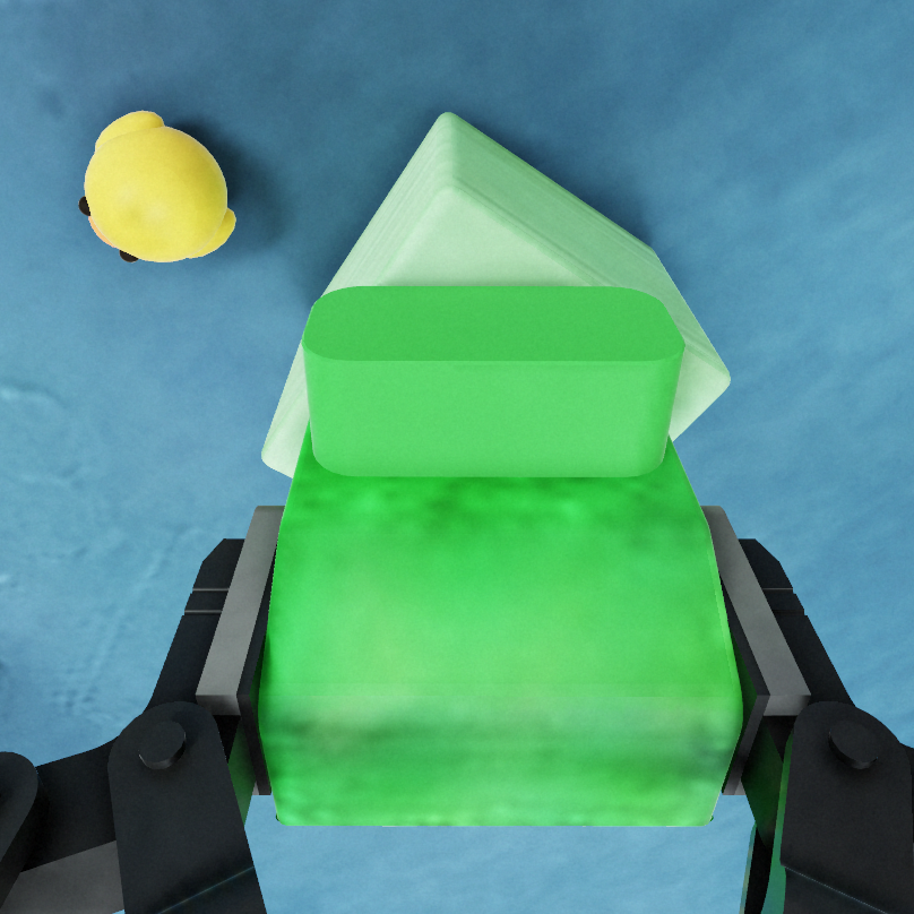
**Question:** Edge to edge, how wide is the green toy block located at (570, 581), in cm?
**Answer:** I'd say 6 cm.

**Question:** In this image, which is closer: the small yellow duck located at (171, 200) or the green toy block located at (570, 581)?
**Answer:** The closer one is the green toy block.

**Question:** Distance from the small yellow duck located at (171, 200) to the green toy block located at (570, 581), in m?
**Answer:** It comes to 0.12 m.

